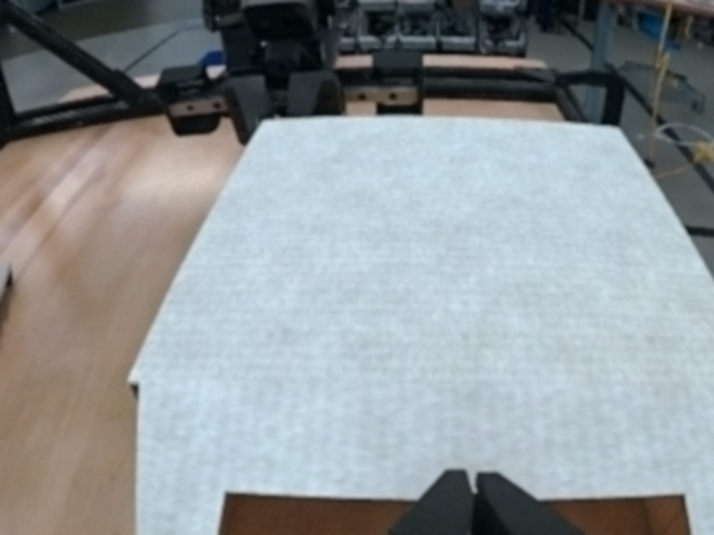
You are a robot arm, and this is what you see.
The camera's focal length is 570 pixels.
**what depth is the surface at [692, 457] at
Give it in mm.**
132mm

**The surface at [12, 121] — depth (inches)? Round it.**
27in

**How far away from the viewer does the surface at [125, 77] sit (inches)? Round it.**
26in

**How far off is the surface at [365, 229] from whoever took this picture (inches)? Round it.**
9in

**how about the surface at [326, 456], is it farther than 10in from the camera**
No

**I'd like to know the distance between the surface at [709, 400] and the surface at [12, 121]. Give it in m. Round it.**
0.83m

